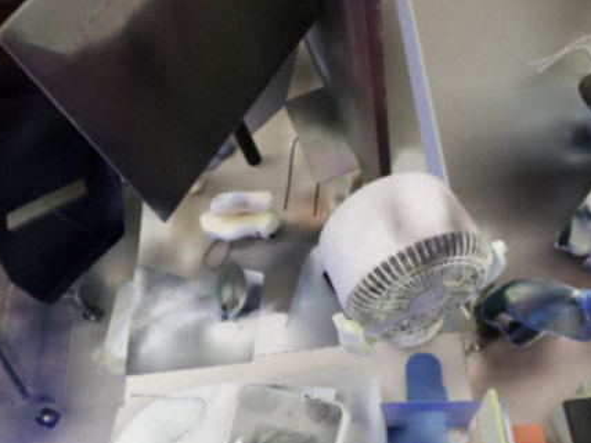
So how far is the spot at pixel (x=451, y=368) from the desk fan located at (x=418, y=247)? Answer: About 26.4 centimeters
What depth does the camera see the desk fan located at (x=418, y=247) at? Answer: About 65.7 centimeters
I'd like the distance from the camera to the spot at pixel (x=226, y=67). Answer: About 71.8 centimeters
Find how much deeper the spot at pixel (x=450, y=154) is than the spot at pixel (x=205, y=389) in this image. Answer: About 20.2 centimeters
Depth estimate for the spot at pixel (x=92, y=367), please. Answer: About 176.4 centimeters
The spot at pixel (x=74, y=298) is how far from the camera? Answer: About 185.1 centimeters
